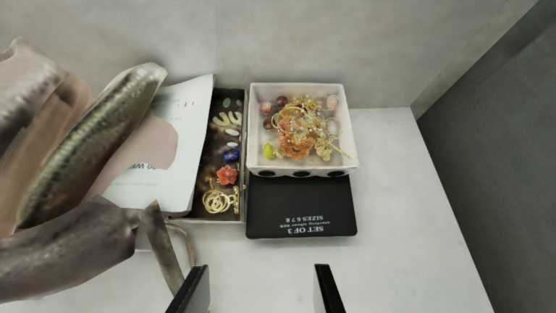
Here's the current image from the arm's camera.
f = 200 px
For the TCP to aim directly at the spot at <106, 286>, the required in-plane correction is 17 centimeters left and 9 centimeters down.
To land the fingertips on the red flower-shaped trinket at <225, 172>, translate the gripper 4 centimeters left, 3 centimeters up and 11 centimeters forward.
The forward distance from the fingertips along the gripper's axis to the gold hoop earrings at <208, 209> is 10 centimeters.
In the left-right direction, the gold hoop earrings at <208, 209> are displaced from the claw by 6 centimeters left.
